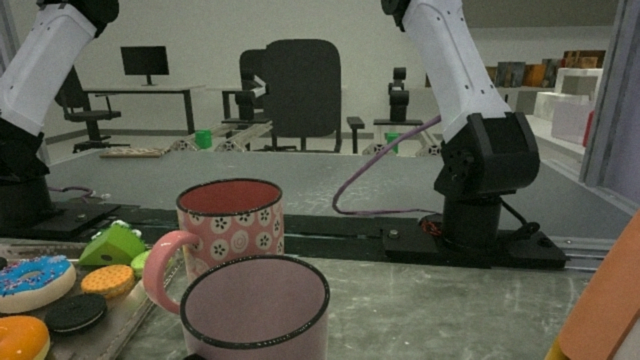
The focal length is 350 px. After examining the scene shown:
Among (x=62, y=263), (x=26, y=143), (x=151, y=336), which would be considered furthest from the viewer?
(x=26, y=143)

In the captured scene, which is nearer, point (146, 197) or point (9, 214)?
point (9, 214)

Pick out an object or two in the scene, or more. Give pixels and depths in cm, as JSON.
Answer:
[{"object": "blue donut", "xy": [42, 283], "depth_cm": 32.7}, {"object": "green wedge", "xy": [119, 234], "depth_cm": 38.3}, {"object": "brown white rectangular slab", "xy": [154, 154], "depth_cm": 87.8}, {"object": "black cookie", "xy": [86, 314], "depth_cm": 30.3}, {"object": "orange cookie", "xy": [106, 279], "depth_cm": 35.4}]

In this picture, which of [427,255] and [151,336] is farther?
[427,255]

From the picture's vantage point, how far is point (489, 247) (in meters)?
0.398

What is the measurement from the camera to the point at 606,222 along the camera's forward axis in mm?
499

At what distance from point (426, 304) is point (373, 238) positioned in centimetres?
14.1

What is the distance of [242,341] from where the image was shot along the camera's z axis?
266 millimetres

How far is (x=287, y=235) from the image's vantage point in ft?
1.575

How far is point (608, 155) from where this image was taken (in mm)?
622

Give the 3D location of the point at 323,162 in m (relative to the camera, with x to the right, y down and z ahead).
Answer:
(0.008, -0.041, 0.822)

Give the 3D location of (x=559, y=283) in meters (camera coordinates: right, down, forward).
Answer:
(0.249, 0.107, 0.367)

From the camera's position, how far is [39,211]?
49.8 cm

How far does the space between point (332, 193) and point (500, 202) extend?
29.2 cm

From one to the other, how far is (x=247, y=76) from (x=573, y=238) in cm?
105.5

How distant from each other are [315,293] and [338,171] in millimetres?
522

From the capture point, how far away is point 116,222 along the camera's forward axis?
15.19 inches

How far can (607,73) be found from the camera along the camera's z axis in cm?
59.6
